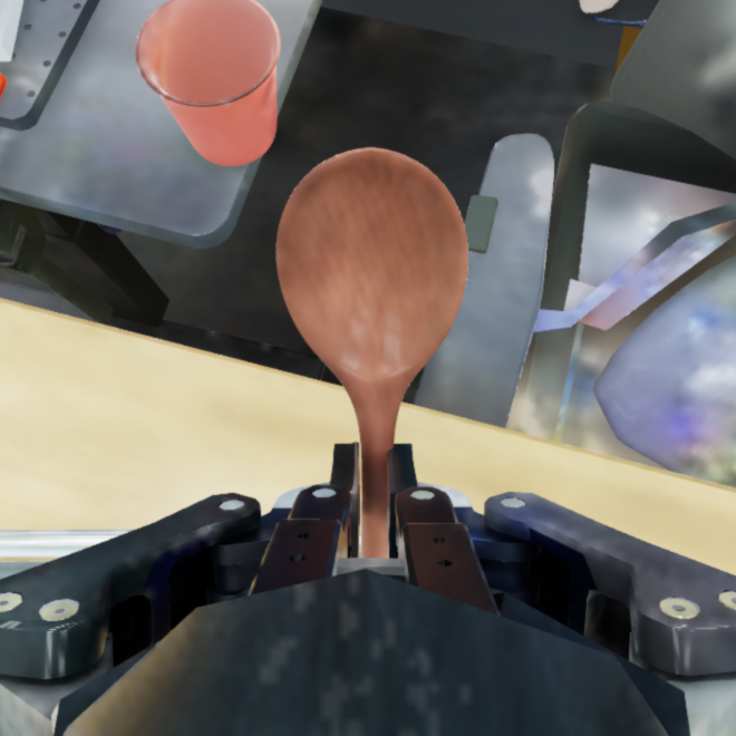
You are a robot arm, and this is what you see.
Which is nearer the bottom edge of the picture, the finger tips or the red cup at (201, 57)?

The finger tips.

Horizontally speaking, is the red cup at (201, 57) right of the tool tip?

No.

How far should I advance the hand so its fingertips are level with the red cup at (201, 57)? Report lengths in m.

0.281m.

